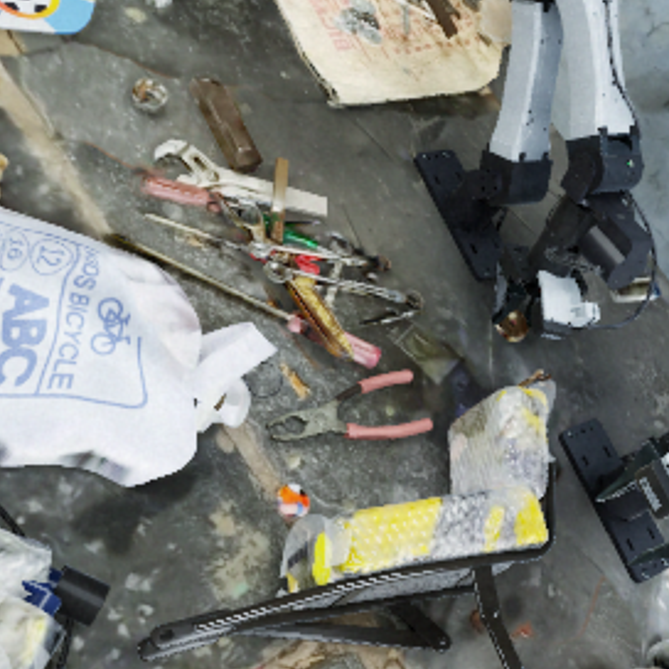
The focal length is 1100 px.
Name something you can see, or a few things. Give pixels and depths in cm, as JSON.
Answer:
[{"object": "white bag", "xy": [33, 384], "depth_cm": 103.0}]

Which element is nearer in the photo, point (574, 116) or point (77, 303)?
point (77, 303)

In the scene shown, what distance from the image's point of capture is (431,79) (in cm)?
155.8

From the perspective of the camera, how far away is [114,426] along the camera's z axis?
1.064 meters

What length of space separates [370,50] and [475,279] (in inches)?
14.58

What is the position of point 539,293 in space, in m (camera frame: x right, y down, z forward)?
(0.248, -0.049, 1.313)

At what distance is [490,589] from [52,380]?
0.449m

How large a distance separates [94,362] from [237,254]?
27.8 centimetres

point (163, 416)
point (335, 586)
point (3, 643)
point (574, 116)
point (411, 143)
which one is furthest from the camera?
point (411, 143)

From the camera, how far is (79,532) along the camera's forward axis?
1061 mm

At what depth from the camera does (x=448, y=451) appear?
1277 mm

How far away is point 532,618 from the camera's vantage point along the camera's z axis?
1.220 meters

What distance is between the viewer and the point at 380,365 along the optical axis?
4.243 feet

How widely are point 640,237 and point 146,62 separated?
634mm

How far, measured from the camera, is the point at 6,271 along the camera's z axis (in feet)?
3.327

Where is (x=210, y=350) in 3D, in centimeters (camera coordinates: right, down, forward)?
(-12.9, 1.5, 118.4)

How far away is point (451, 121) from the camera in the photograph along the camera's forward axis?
154.8 centimetres

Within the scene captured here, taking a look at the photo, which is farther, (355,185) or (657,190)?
(657,190)
